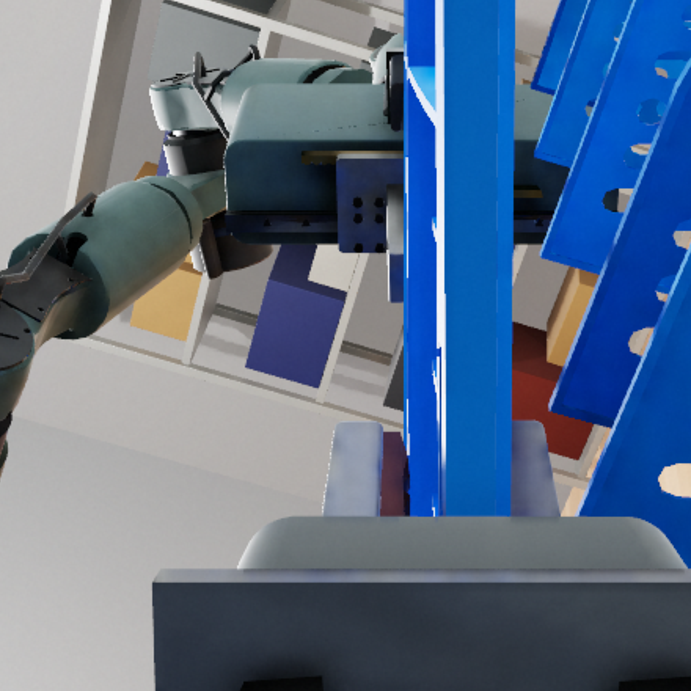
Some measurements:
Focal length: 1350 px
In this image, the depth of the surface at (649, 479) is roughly 21 centimetres.
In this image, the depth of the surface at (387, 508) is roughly 14 centimetres.
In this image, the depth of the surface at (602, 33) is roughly 39 centimetres.
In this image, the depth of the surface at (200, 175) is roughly 94 centimetres.
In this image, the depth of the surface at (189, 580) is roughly 6 centimetres.
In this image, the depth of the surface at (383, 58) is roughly 64 centimetres.
